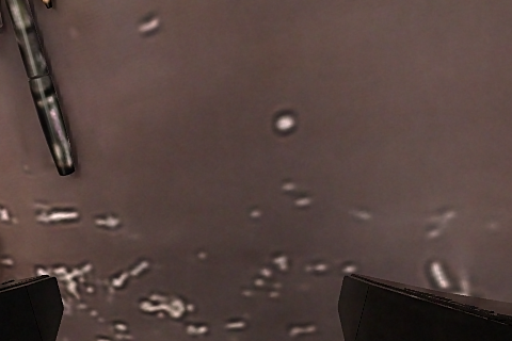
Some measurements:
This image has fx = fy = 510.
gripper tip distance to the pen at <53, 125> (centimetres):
14.0
